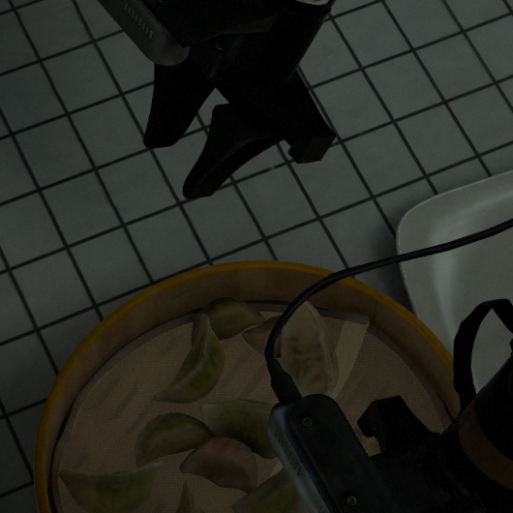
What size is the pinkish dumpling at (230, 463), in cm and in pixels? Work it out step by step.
Actual size: about 4.0 cm
Endpoints: (193, 450), (257, 474)
Size in pixels = sqrt((257 - 193)^2 + (474 - 450)^2) = 68 px
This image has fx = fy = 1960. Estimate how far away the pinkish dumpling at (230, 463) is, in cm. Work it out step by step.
Depth = focal length * actual size / size in pixels = 1960 * 4.0 / 68 = 115.3 cm
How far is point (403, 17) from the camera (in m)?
1.366
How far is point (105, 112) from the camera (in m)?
1.312
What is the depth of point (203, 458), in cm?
114.7
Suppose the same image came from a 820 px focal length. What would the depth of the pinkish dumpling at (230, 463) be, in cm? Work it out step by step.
Depth = focal length * actual size / size in pixels = 820 * 4.0 / 68 = 48.2 cm
